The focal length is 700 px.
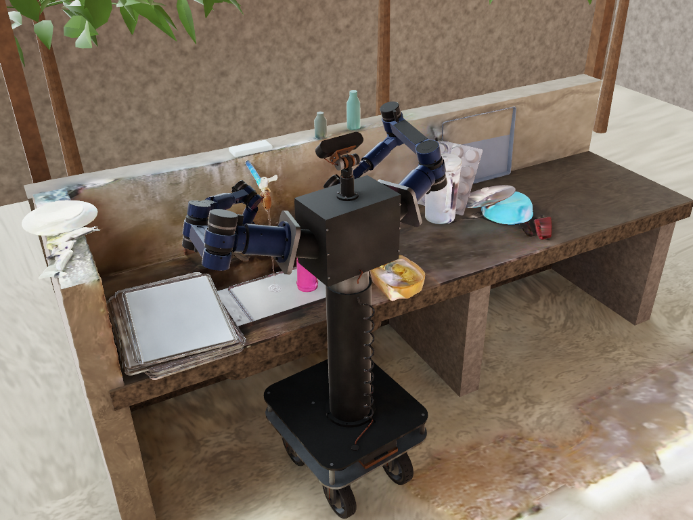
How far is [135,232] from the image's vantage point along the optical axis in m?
2.802

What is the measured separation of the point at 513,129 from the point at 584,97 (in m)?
0.476

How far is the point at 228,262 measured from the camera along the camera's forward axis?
208.8cm

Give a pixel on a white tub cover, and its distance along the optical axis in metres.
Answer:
(82, 211), 2.387 metres

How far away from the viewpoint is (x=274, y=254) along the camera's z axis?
7.001ft

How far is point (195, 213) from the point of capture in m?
2.287

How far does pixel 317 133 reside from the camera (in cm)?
300.6

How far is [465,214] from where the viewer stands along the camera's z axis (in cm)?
324.1

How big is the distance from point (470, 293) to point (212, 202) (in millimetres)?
1206

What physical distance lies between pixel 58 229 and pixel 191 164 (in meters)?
0.670

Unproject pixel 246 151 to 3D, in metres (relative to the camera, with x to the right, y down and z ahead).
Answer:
(-0.415, -0.449, 2.877)

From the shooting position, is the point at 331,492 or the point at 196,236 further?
the point at 331,492

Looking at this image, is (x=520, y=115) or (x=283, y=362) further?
(x=520, y=115)

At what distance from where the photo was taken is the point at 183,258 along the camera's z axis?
115.75 inches

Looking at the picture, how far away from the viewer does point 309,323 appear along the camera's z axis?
254.8 centimetres

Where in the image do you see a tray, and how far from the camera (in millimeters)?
(122, 305), 2565 millimeters

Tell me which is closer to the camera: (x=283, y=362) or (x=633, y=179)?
(x=283, y=362)

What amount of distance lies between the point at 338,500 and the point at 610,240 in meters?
1.670

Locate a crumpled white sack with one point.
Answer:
(59, 246)

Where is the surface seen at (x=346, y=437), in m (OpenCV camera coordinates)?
(-0.001, 0.655, 2.577)
